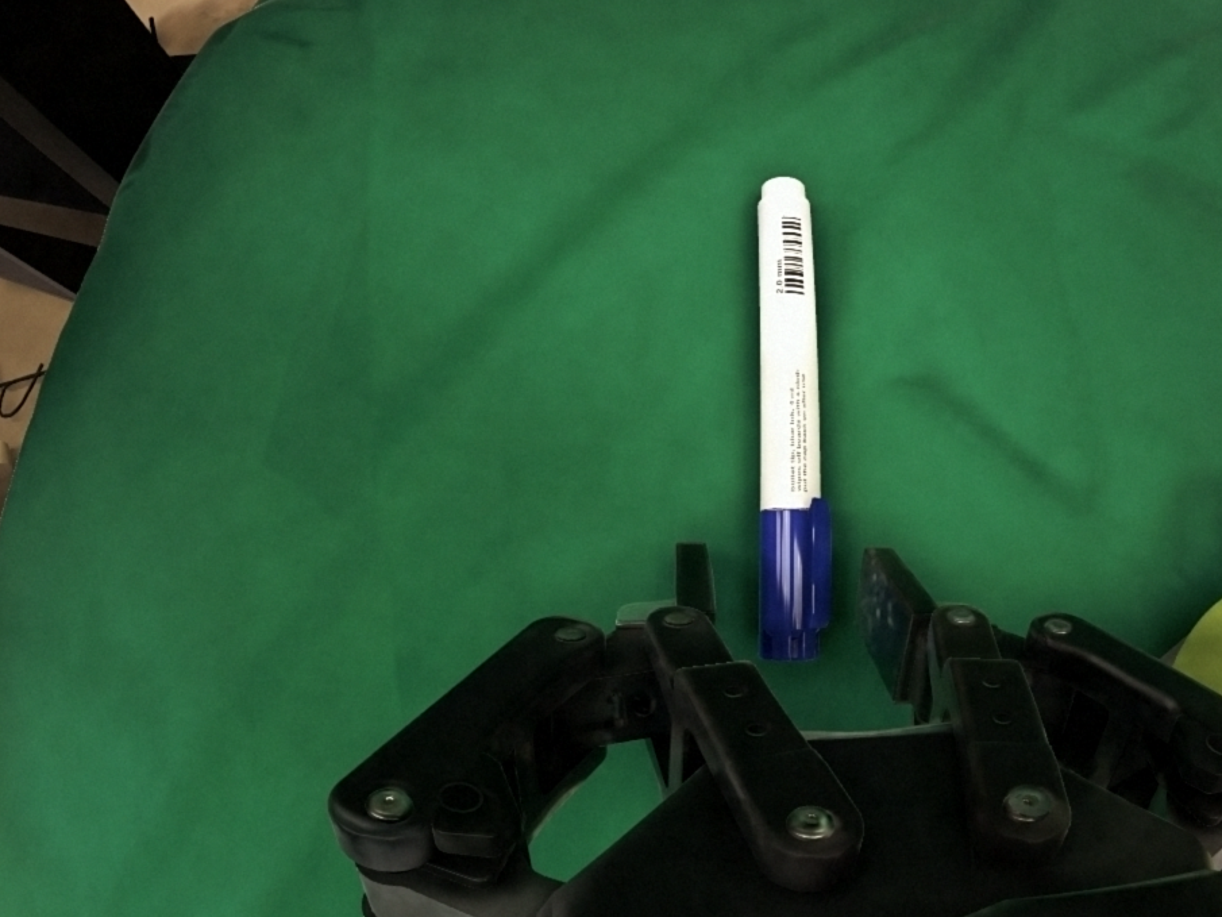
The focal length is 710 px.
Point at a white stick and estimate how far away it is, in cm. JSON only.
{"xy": [791, 397], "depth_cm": 17.6}
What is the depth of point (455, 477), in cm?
18.5
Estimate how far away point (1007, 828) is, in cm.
6.4
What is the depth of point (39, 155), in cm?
38.4
